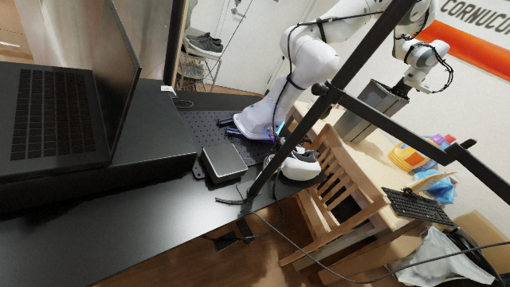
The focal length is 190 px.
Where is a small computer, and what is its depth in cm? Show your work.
Pixel: (224, 158)
Opposite edges: (216, 145), (232, 179)
Size in the image = √((232 − 216)² + (179 − 145)²) = 38 px
Real size ≈ 12.5 cm
Depth = focal length × real size / size in the image = 190 × 12.5 / 38 = 62.5 cm
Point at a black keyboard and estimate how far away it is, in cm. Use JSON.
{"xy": [413, 208], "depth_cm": 90.4}
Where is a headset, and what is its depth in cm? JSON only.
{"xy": [307, 169], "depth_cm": 68.5}
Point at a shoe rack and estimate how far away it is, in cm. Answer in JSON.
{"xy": [197, 53], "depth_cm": 151.6}
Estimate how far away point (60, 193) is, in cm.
37.3
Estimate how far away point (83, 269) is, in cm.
33.6
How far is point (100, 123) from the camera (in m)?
0.43
